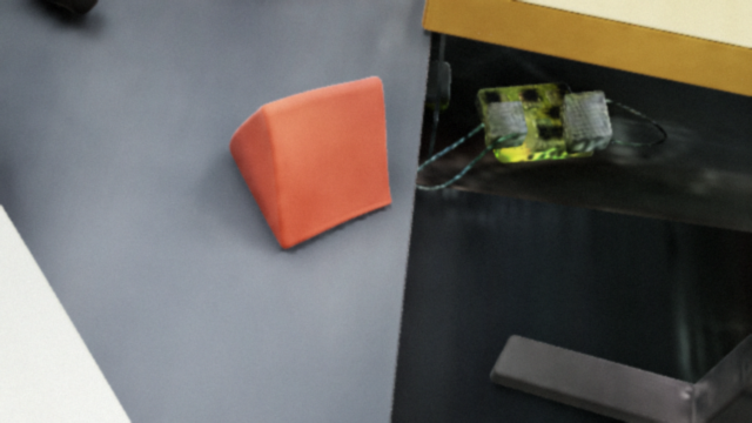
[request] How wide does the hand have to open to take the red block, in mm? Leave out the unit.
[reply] 52
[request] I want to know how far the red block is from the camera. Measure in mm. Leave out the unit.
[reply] 287
